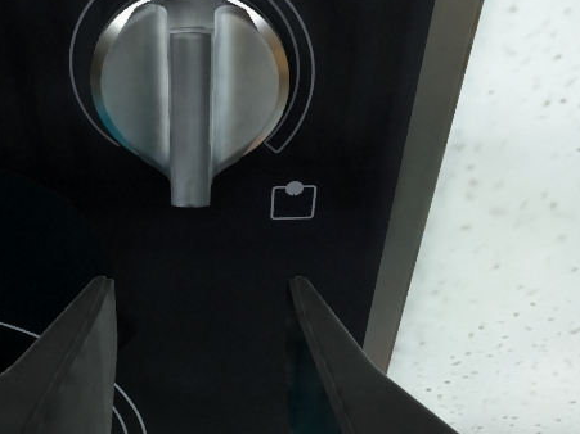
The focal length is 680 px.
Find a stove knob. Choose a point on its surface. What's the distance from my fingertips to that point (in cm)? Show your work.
Where the fingertips would meet: at (201, 313), depth ≈ 10.5 cm
Stove knob: at (181, 54), depth ≈ 12.1 cm
Ahead = object depth − fingertip depth = 12.1 − 10.5 = 1.6 cm
Right of the fingertips ≈ -0.4 cm
Down from the fingertips ≈ -4.5 cm
Distance = √(ahead² + right² + down²) = √(1.6² + (-0.4)² + (-4.5)²) = 4.8 cm
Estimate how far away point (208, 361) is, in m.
0.212
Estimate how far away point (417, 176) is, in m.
0.167
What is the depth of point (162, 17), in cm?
12.7
